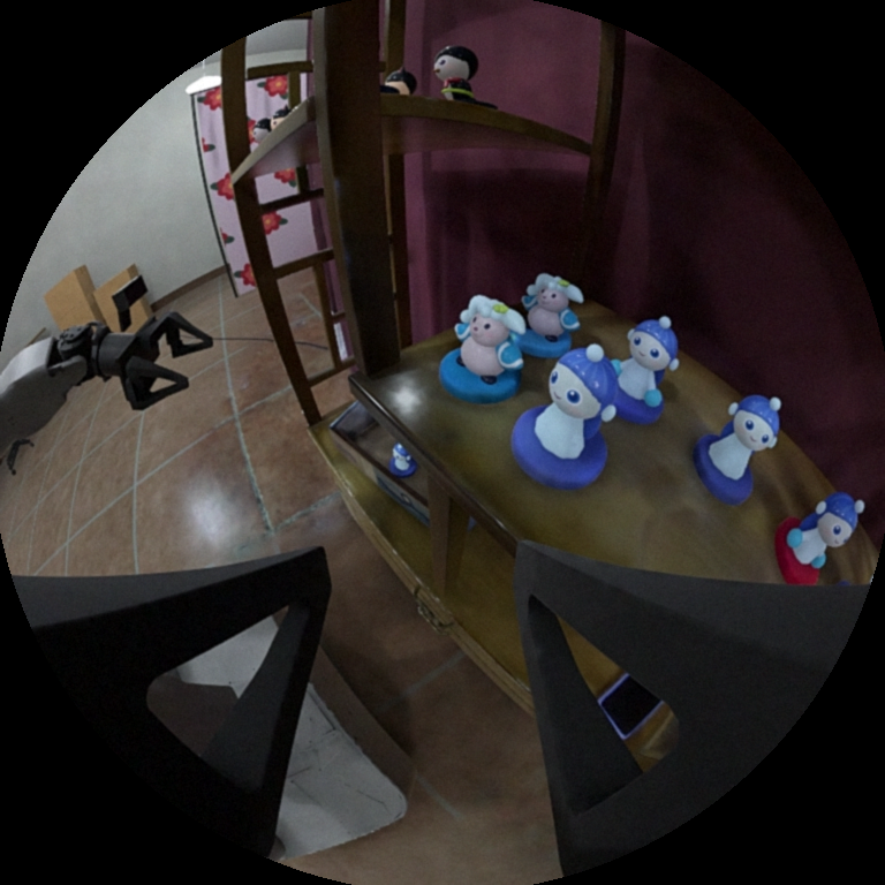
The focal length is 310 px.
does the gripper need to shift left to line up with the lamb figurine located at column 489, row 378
No

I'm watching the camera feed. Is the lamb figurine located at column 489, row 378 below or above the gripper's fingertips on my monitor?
Above

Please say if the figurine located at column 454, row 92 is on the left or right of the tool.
Right

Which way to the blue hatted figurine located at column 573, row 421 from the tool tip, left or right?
Right

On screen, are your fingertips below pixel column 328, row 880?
No

